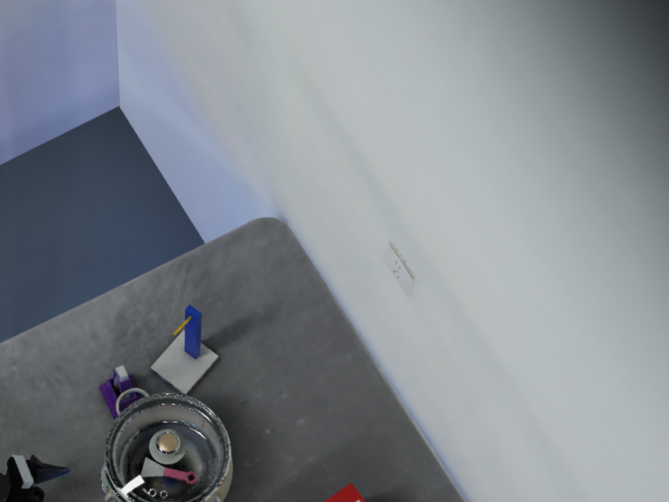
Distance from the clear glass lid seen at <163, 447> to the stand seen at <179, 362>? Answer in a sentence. The direct distance between the stand seen at <179, 362> and the clear glass lid seen at <163, 447> works out to 1.0ft.
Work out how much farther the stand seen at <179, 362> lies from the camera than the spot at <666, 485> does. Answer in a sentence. The camera's distance to the stand seen at <179, 362> is greater than its distance to the spot at <666, 485> by 3.7ft.
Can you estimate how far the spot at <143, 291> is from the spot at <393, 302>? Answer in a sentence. The Euclidean distance from the spot at <393, 302> to the spot at <143, 291> measures 2.0ft.
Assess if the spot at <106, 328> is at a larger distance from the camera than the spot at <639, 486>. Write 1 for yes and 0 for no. 1
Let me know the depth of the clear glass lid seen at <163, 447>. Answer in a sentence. The clear glass lid seen at <163, 447> appears at a camera distance of 14.6ft.
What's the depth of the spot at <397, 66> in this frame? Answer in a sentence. The distance from the camera to the spot at <397, 66> is 12.4ft.
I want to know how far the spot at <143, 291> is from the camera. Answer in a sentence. In this image, the depth of the spot at <143, 291> is roughly 15.7ft.
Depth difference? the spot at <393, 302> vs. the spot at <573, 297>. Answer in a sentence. From the viewpoint, the spot at <393, 302> is farther than the spot at <573, 297> by approximately 2.9ft.
